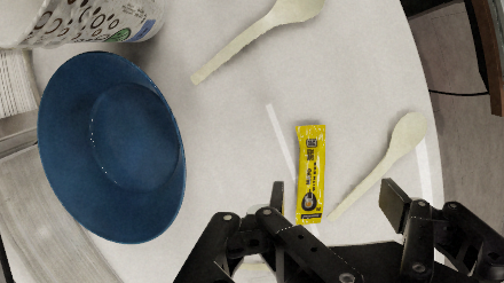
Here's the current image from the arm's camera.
<question>Lateral shift needed to align the end effector with the yellow packet seen at (314, 203) in millimetres? Use a full sentence.</question>
<answer>The off-center distance of the yellow packet seen at (314, 203) from the gripper centerline is 3 mm to the left.</answer>
<question>Is the blue bowl seen at (89, 163) sitting left or right of the fingertips? Use a full sentence.</question>
<answer>The blue bowl seen at (89, 163) lies to the gripper's left.</answer>
<question>Must the end effector translate rightward to align with the plastic spoon seen at (297, 0)? (yes/no)</question>
<answer>No</answer>
<question>Compute the up-down displacement of the plastic spoon seen at (297, 0) from the gripper's pointing axis in the gripper's own frame. Use millimetres. Use a full sentence.</question>
<answer>In the wrist view, the vertical jog that puts the tool tip in line with the plastic spoon seen at (297, 0) is 149 mm up.</answer>
<question>Give the two-axis move, ignoring depth, that centers the gripper on the point at (102, 218). Use millimetres. Use a full sentence.</question>
<answer>Centering the claw on the point at (102, 218) means moving it 220 mm to the left and 53 mm down.</answer>
<question>For the point at (113, 75), what's the left/right correction for the gripper in millimetres? Use a full sentence.</question>
<answer>The off-center distance of the point at (113, 75) from the gripper centerline is 190 mm to the left.</answer>
<question>how much do i slide the jaws over and up or down so they're lined up on the point at (115, 62)
Use millimetres. Use a full sentence.</question>
<answer>In the plane at right angles to the fingers, the tool must move to align with the point at (115, 62) by 167 mm to the left and 96 mm up.</answer>
<question>gripper pushed 20 mm where it points... still short of the blue bowl seen at (89, 163)? (yes/no)</question>
<answer>Yes</answer>
